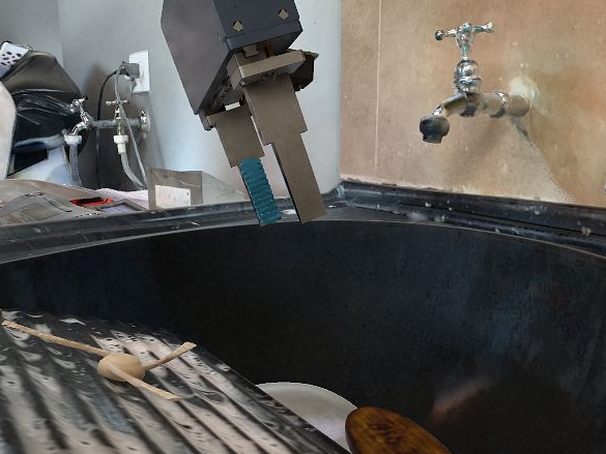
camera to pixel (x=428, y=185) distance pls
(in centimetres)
I'd estimate 60.9 cm.
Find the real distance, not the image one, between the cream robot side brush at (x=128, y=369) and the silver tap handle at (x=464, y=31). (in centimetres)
The distance is about 35.7 cm.
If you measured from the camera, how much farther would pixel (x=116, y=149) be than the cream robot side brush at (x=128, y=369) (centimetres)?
It's 118.0 cm farther away.
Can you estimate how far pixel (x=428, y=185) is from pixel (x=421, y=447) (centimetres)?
My estimate is 29.3 cm.
